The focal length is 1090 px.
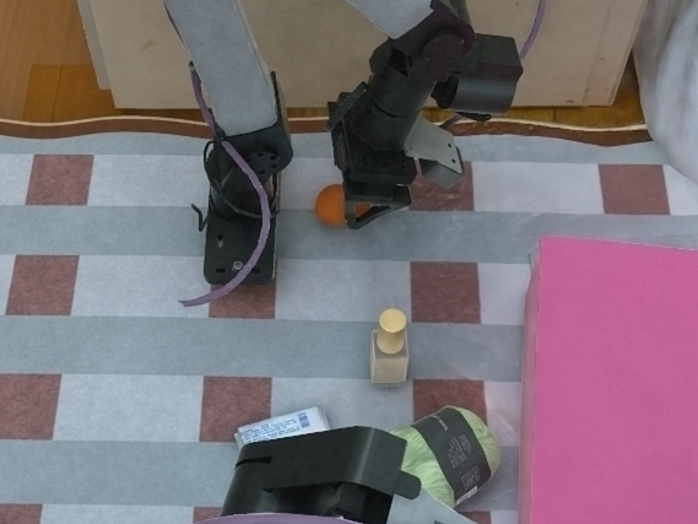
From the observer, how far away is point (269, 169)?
1027 mm

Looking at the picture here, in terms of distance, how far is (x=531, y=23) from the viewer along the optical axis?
3.751 ft

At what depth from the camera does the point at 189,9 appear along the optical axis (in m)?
0.865

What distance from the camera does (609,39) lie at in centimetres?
116.5

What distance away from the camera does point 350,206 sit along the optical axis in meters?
1.068

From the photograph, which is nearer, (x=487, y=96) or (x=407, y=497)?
(x=407, y=497)

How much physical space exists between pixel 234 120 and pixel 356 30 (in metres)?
0.228

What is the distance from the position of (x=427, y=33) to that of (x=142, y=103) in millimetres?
430

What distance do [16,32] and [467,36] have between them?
634 millimetres

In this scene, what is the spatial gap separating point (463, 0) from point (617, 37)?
0.295 metres

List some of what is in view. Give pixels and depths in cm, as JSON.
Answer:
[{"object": "beige foundation bottle", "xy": [387, 376], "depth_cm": 103.9}]

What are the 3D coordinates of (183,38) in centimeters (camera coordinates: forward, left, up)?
(89.9, 13.5, 18.2)

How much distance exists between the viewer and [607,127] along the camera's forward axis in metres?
1.245

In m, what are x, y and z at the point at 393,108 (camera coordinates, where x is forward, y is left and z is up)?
(1.002, -0.040, 0.139)

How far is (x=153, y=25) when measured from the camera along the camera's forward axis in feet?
3.708

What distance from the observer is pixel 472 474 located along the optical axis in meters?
0.959

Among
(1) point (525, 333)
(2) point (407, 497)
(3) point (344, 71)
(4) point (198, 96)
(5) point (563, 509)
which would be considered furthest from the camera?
(3) point (344, 71)

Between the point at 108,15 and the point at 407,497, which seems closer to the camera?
the point at 407,497
